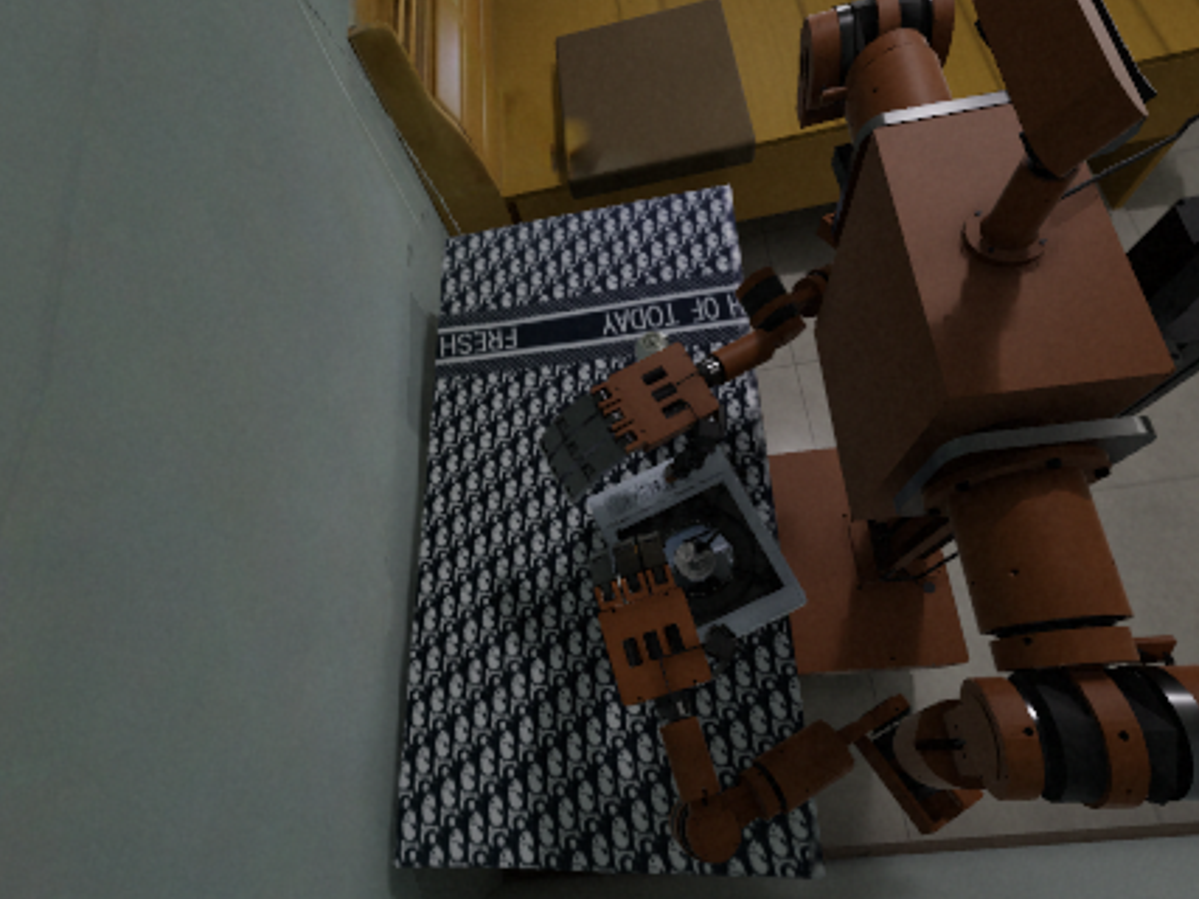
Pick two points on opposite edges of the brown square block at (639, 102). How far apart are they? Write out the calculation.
Real span ≈ 52.2 cm
Edges: (562, 122), (741, 78)
Span in the image = sqrt((741 - 562)^2 + (122 - 78)^2) = 184 px
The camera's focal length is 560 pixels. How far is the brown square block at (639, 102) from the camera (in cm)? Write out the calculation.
Depth = focal length * real span / span in the image = 560 * 52.2 / 184 = 158.9 cm
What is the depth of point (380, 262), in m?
1.28
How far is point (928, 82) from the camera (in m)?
0.59
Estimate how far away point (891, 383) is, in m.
0.54
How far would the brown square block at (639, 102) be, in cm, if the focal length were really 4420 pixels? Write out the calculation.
Depth = focal length * real span / span in the image = 4420 * 52.2 / 184 = 1253.9 cm
